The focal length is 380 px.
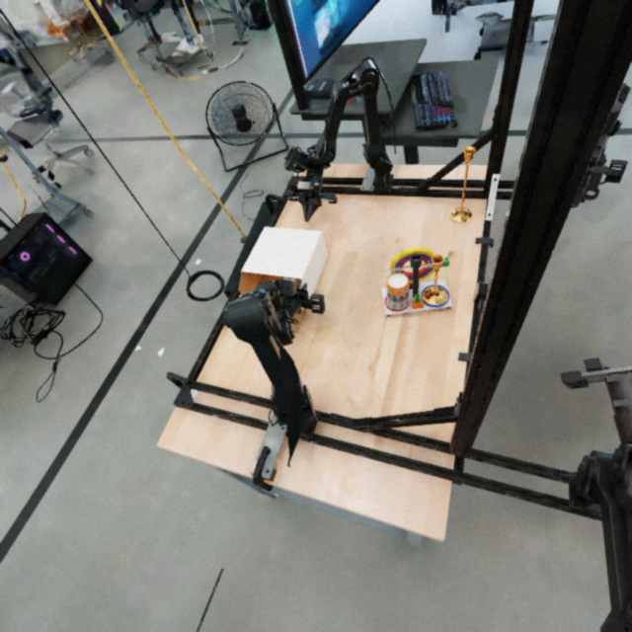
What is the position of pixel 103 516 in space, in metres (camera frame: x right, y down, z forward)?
(-1.006, 0.950, 1.794)

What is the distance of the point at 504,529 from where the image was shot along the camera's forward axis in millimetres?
1442

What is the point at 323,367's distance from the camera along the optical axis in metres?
1.043

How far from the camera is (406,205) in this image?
133.5cm

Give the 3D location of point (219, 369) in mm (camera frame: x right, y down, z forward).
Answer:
(-282, 157, 1110)

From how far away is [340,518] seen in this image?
157.9 cm

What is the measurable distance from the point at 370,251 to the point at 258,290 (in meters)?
0.598

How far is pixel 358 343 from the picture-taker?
1.064 meters

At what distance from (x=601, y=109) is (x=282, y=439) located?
33.79 inches

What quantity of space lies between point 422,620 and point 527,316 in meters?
1.400

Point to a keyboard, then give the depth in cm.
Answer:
(426, 109), 155.5 cm

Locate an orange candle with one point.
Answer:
[397,282]

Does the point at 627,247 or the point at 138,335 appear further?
the point at 138,335

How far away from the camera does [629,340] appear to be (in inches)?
68.51

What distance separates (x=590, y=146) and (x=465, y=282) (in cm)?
90.1

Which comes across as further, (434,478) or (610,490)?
(434,478)

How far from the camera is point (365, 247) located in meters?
1.264

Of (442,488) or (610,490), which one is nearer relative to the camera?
(610,490)

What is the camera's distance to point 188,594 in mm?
1541
